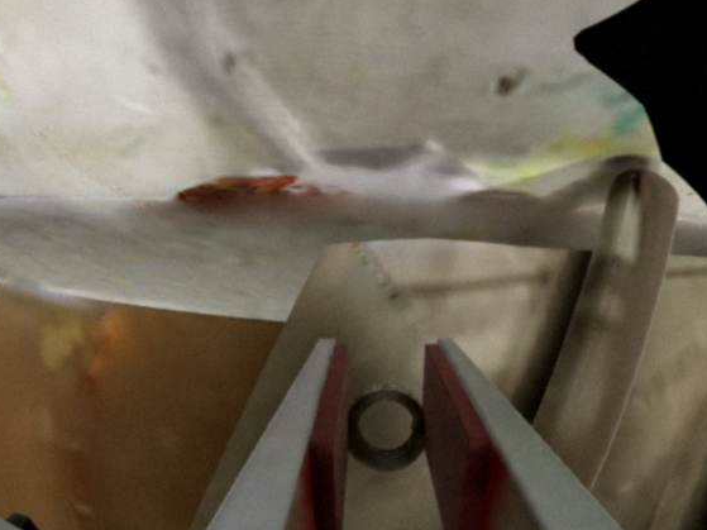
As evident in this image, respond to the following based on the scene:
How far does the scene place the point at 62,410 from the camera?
0.116 m

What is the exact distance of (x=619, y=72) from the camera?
0.013 meters

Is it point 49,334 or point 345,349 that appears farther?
point 49,334

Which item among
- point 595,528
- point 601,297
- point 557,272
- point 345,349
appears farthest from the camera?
point 557,272

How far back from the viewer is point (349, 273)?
0.128m

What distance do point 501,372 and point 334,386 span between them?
7.4 cm

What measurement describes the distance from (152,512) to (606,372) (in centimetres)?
15.1

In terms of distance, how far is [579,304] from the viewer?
0.110 metres

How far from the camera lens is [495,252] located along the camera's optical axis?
0.128 meters

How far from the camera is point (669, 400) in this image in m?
0.107

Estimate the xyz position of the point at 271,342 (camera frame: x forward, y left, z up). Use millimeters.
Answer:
(123, 26, -25)

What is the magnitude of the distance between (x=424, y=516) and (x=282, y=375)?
0.063 metres

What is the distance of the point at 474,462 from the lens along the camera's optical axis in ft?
0.143

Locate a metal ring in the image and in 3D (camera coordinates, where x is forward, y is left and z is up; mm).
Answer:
[356,410], at (79, 0, -31)

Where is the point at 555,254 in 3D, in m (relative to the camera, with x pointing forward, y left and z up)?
(0.127, -0.072, 0.003)

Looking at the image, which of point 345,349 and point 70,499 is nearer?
point 345,349

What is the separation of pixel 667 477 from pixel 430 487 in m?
0.093

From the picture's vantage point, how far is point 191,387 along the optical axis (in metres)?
0.119
